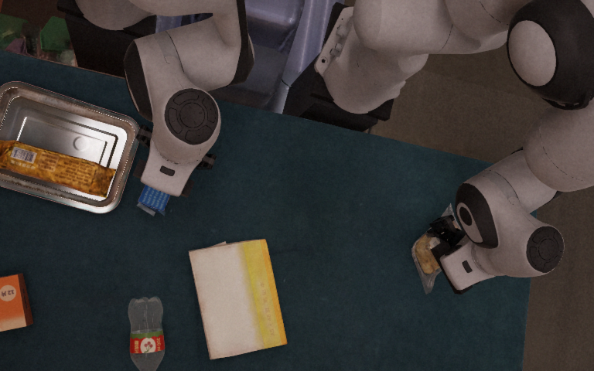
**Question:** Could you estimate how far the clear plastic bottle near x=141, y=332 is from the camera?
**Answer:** about 1028 millimetres

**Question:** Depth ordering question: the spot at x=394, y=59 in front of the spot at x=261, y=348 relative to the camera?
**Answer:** yes

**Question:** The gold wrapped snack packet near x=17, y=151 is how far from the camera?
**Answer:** about 1016 millimetres

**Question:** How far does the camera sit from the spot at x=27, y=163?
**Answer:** about 1017 millimetres

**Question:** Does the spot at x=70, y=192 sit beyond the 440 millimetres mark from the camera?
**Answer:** yes

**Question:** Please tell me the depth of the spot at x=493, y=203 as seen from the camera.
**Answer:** about 913 millimetres

